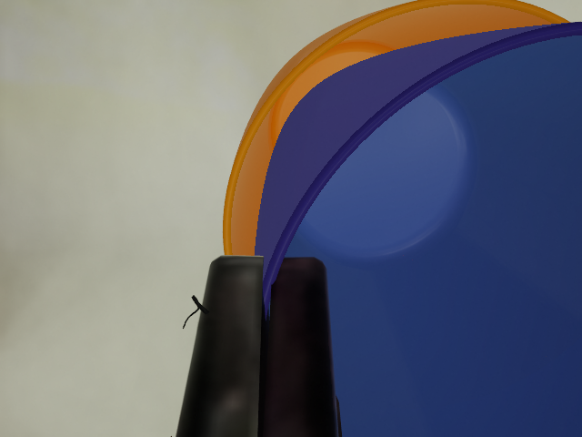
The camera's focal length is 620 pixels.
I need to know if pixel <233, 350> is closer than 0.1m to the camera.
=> Yes.
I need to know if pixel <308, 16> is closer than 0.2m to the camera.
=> Yes.
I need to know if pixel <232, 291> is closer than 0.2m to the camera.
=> Yes.
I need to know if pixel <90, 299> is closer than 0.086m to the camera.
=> No.
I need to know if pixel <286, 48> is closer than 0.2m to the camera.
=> Yes.
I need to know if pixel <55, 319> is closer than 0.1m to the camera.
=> No.
